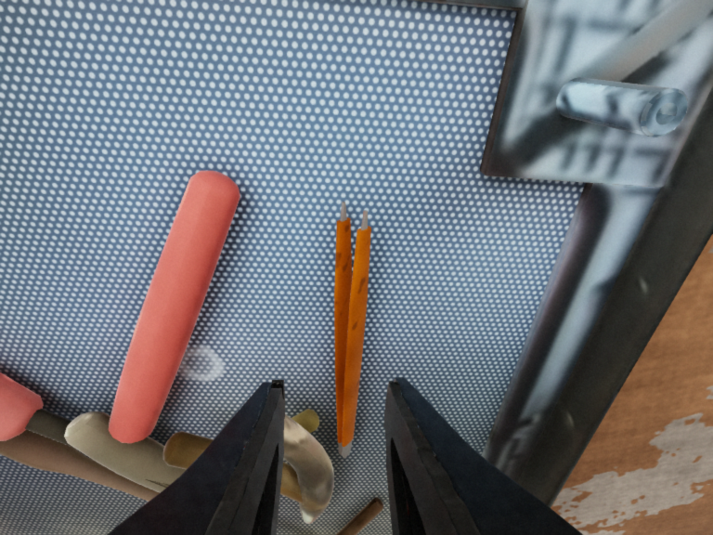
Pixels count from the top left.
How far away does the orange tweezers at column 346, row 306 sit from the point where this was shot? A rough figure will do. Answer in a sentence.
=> It's 11 cm away.
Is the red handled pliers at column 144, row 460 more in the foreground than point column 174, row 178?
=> No.
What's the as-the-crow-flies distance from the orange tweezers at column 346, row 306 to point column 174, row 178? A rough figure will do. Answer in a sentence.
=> I'd say 6 cm.
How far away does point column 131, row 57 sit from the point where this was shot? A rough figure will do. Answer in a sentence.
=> It's about 8 cm away.
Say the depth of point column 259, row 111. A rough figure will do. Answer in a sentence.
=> The depth is 9 cm.
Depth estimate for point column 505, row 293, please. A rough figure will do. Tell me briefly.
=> Approximately 12 cm.
